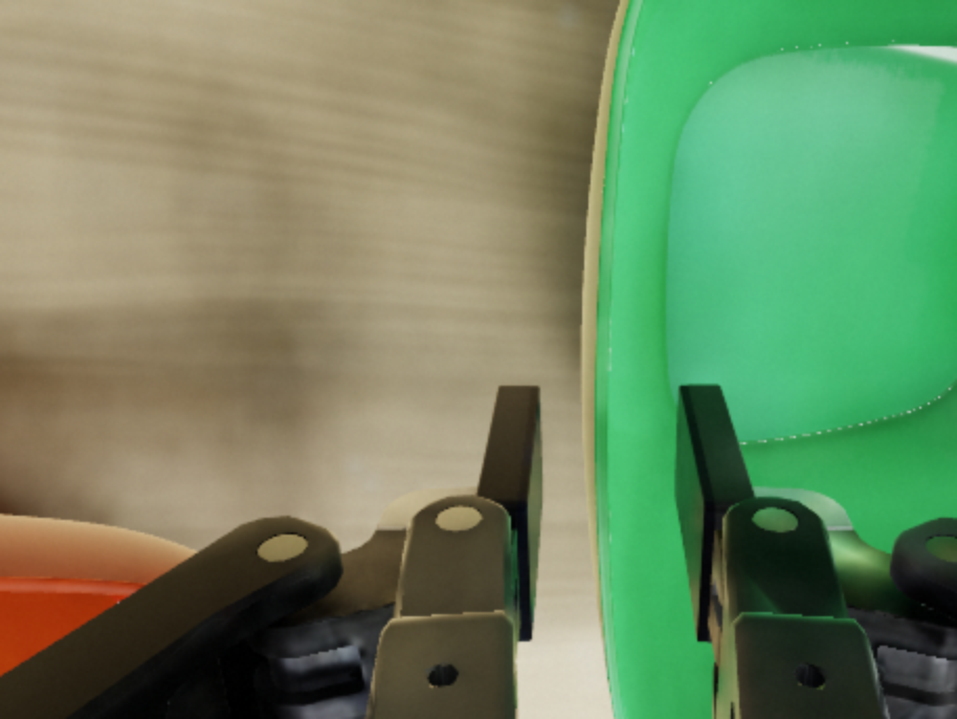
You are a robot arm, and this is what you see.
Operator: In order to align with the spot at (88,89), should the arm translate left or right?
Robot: Left.
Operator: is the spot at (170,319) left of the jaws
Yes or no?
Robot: Yes.
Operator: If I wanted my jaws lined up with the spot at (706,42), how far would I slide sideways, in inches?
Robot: Right 0.9 in.
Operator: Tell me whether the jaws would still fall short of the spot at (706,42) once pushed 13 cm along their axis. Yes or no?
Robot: No.
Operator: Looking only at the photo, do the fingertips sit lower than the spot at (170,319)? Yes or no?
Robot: Yes.
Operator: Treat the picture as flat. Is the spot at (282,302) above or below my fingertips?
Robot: Above.
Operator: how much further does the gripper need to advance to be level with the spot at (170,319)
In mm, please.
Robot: About 48 mm.
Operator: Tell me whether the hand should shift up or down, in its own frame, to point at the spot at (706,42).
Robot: Up.
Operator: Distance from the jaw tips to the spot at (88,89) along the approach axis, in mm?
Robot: About 46 mm.
